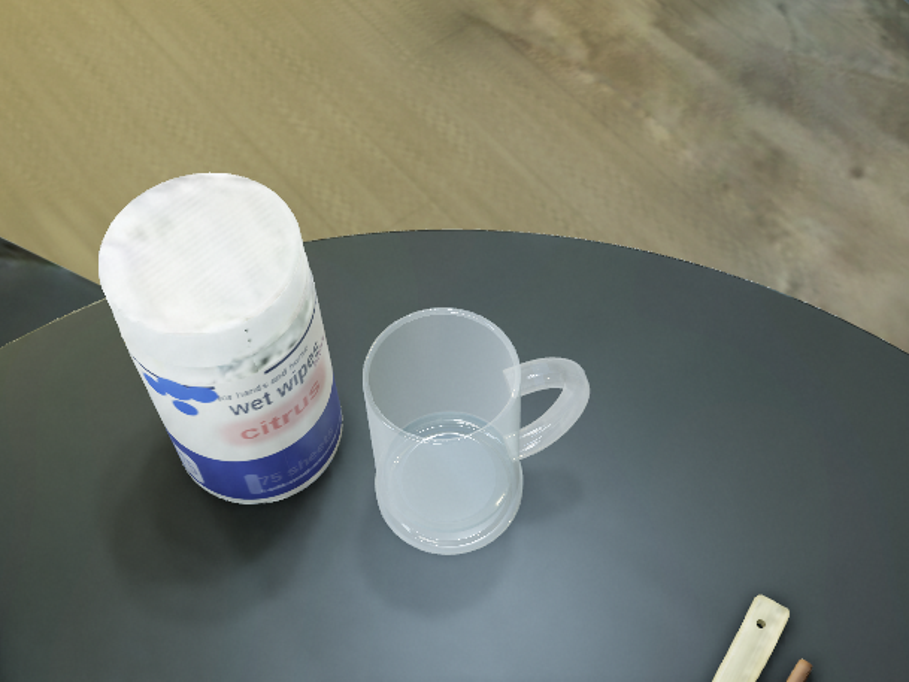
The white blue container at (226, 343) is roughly 10.5 centimetres across.
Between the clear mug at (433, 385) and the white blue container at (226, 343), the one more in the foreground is the white blue container.
